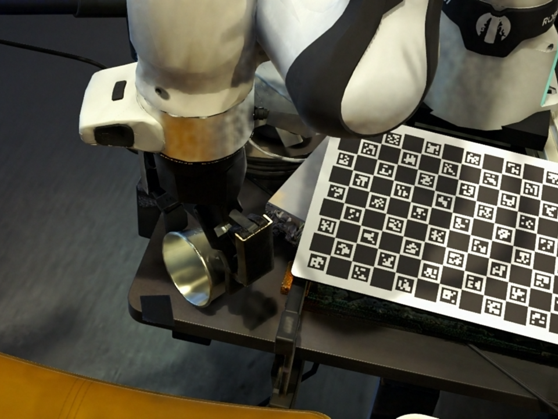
The z-distance from the camera to pixel 283,36 is 62.4cm.
Seen from the camera, pixel 272,362 lies at a depth of 171.5cm.
Looking through the camera, pixel 220,22 is about 61.8cm away.
Of pixel 429,29 and pixel 494,167, the one farther from the camera is pixel 494,167.
